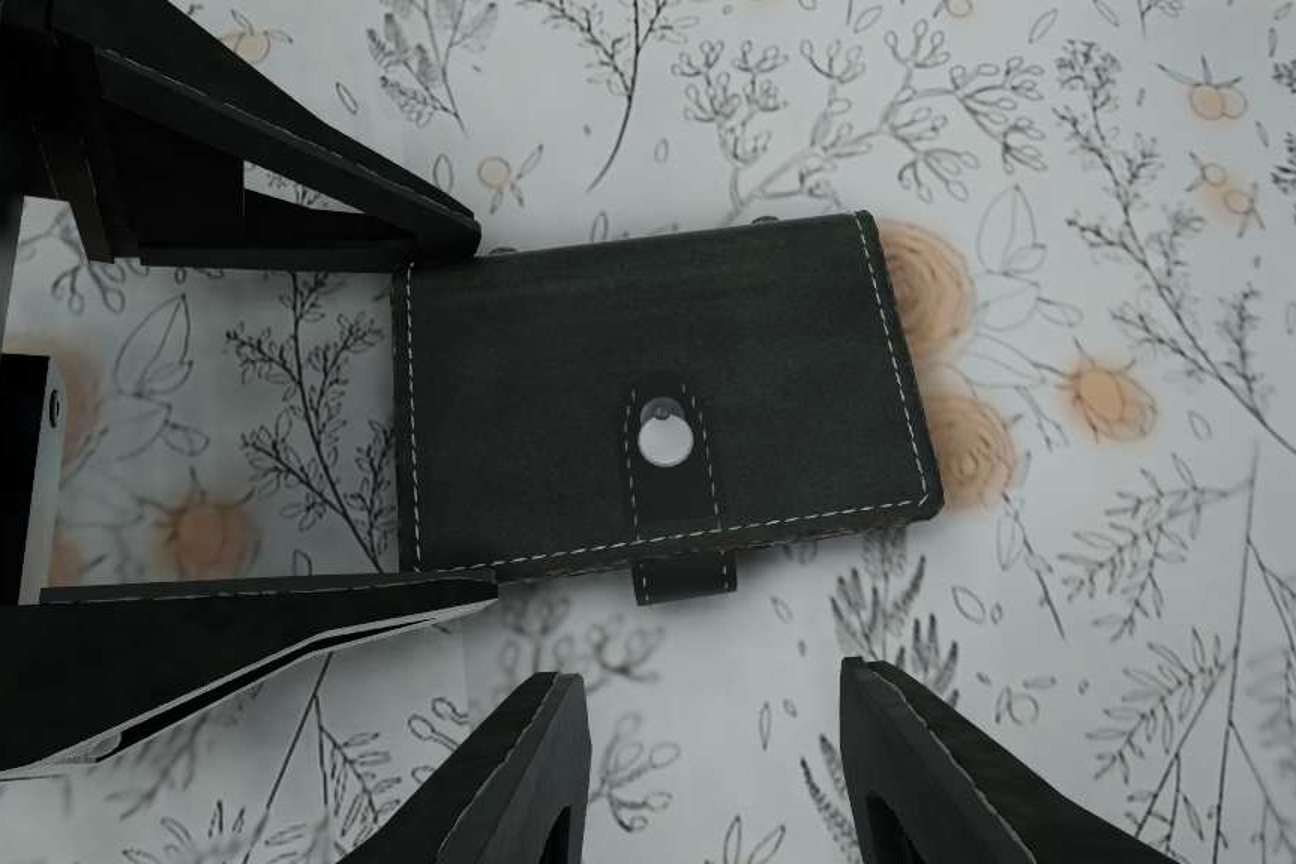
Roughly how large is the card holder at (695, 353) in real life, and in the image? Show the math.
Real size ~ 10.6 cm
Edges: (393, 448), (917, 386)
Apparent size = sqrt((917 - 393)**2 + (448 - 386)**2) = 528 px
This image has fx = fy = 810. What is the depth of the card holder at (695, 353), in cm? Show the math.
Depth = focal length * real size / apparent size = 810 * 10.6 / 528 = 16.3 cm
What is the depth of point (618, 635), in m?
0.170
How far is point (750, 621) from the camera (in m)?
0.172
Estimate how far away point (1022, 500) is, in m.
0.182
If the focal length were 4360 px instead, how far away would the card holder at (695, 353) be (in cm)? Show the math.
Depth = focal length * real size / apparent size = 4360 * 10.6 / 528 = 87.5 cm
